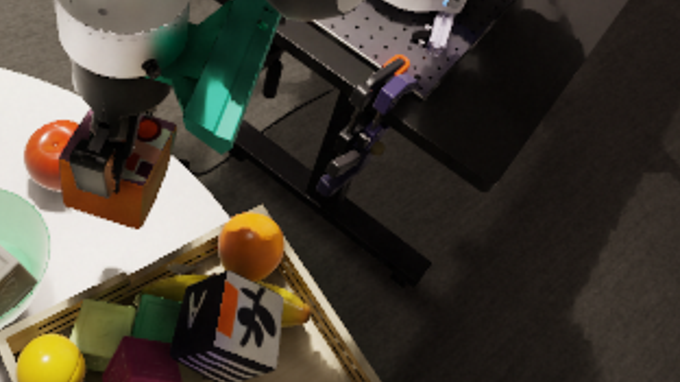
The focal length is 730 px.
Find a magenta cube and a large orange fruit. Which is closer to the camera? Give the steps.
Magenta cube: pixel (129, 376), depth ≈ 64.2 cm
Large orange fruit: pixel (251, 234), depth ≈ 75.7 cm
Depths: 64.2 < 75.7
Answer: magenta cube
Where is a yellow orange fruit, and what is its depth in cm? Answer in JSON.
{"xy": [35, 369], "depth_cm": 63.7}
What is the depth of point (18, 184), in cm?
84.0
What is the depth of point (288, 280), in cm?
82.8
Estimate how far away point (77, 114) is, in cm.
91.4
